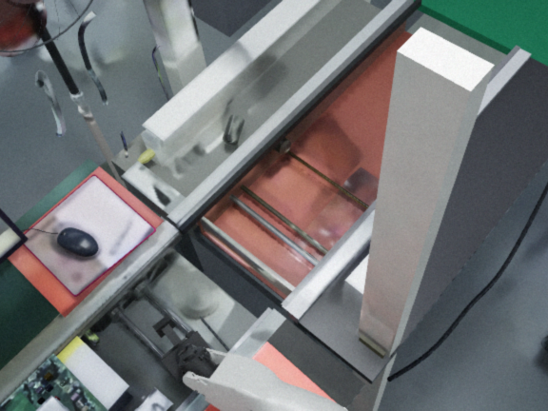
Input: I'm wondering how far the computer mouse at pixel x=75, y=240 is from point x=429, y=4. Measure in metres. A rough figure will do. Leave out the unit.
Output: 1.4
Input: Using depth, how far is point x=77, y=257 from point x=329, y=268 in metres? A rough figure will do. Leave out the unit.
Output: 0.6
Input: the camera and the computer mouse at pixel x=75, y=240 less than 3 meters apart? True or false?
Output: True.
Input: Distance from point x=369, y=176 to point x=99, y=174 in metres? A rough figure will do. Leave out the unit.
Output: 0.8
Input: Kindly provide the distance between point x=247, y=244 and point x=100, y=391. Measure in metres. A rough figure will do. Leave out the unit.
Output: 0.6
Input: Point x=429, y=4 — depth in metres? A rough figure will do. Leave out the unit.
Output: 2.1
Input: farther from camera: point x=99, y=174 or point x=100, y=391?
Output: point x=99, y=174
